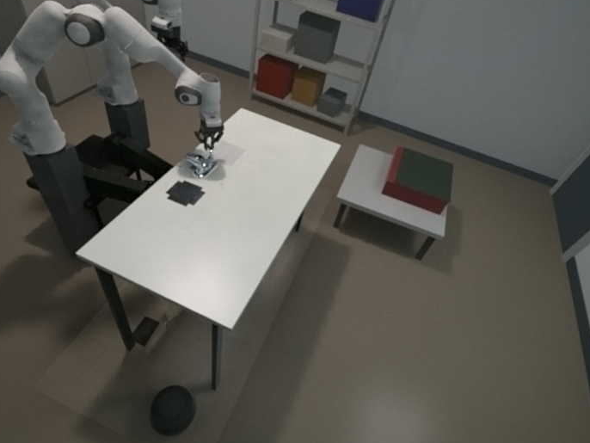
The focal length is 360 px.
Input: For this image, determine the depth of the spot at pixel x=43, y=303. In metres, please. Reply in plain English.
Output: Depth: 1.84 metres.
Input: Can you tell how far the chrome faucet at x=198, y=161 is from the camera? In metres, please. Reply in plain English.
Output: About 1.60 metres.
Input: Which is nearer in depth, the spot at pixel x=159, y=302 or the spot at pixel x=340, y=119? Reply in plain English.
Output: I'd say the spot at pixel x=159, y=302.
